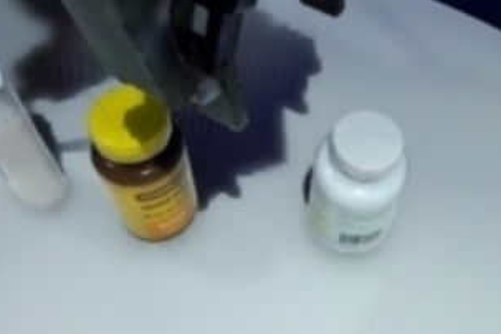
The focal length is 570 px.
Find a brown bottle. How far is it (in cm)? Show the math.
Position in the image: (161, 202)
Edges: (109, 197), (191, 172)
Size in pixels = sqrt((191 - 109)**2 + (197 - 172)**2) = 86 px
Physical size ~ 4.8 cm
Depth = focal length * physical size / size in pixels = 570 * 4.8 / 86 = 31.8 cm
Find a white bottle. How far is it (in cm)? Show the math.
Position in the image: (331, 199)
Edges: (310, 186), (396, 207)
Size in pixels = sqrt((396 - 310)**2 + (207 - 186)**2) = 89 px
Physical size ~ 5.2 cm
Depth = focal length * physical size / size in pixels = 570 * 5.2 / 89 = 33.3 cm
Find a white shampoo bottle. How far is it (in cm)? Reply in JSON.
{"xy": [25, 159], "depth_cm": 32.2}
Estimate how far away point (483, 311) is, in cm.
35.5
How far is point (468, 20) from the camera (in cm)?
50.7
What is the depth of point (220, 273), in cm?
35.5
